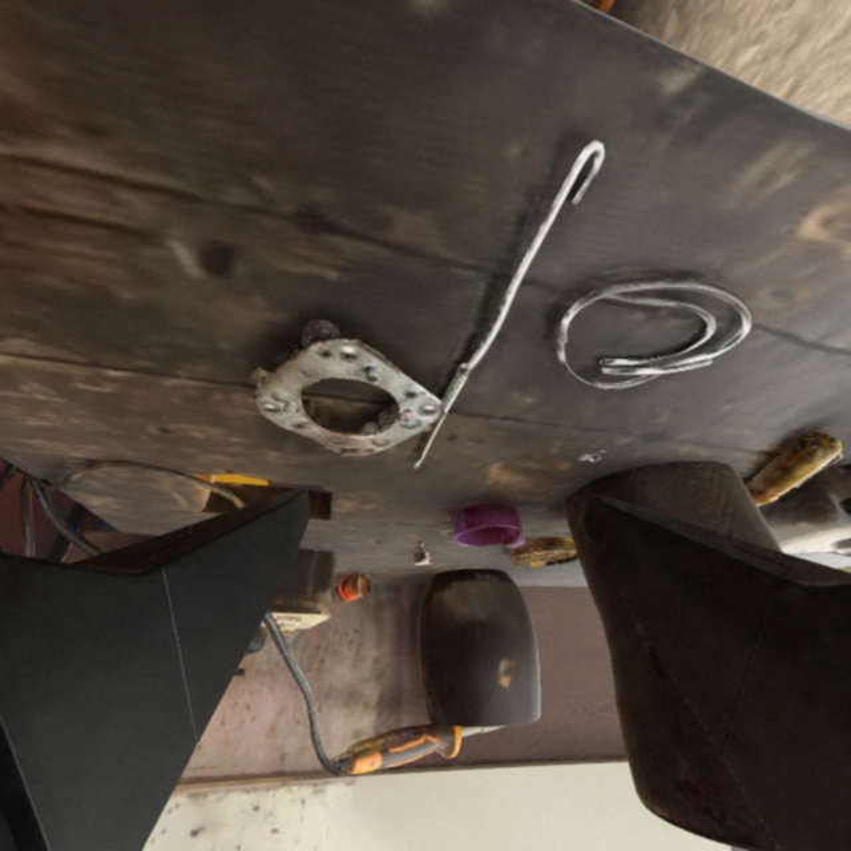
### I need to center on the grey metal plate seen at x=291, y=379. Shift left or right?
Left, judging by the image.

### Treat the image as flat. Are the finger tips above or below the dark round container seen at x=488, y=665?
In the image, the finger tips are above the dark round container seen at x=488, y=665.

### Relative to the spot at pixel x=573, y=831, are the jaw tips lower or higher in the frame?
The jaw tips are higher in the frame.

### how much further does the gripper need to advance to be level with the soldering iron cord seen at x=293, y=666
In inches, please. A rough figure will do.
5 in in the pointing direction.

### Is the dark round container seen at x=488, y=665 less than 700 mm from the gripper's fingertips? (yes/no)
yes

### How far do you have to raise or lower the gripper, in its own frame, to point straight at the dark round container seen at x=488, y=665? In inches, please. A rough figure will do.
You'd move 11 in down.

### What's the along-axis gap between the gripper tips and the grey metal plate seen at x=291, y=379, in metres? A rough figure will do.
Around 0.02 m forward.

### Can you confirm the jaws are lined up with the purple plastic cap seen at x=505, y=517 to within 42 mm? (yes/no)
no

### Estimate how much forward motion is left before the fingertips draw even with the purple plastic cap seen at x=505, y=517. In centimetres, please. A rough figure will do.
Roughly 12 cm ahead of the tips.

